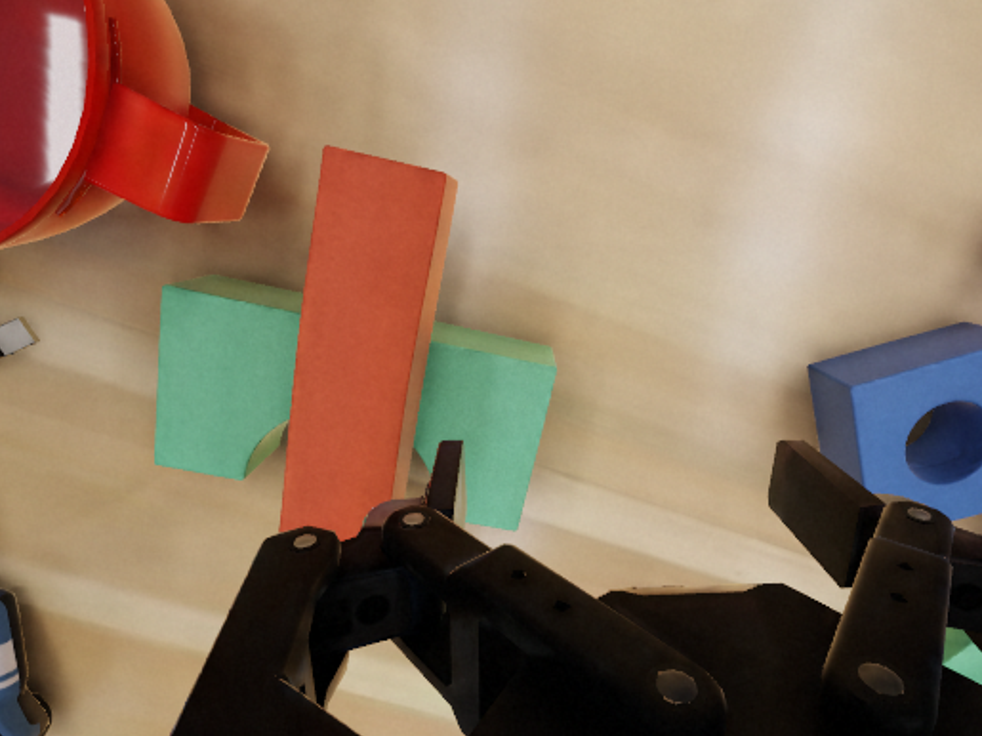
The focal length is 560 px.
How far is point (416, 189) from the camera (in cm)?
16.8
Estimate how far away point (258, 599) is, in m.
0.09
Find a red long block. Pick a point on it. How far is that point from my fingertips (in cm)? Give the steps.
Where the fingertips would meet: at (612, 448), depth ≈ 16.8 cm
Red long block: at (357, 435), depth ≈ 18.7 cm
Forward = object depth − fingertip depth = 18.7 − 16.8 = 1.9 cm
Right of the fingertips ≈ -8.2 cm
Down from the fingertips ≈ -0.2 cm
Total distance = √(forward² + right² + down²) = √(1.9² + (-8.2)² + (-0.2)²) = 8.4 cm
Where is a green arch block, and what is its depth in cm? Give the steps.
Location: (241, 424)
Opposite edges: (212, 474), (234, 278)
Size in the image = √((234 − 212)² + (474 − 278)²) = 197 px
Real size ≈ 8.1 cm
Depth = focal length × real size ÷ size in the image = 560 × 8.1 ÷ 197 = 23.0 cm
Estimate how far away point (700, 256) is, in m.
0.25
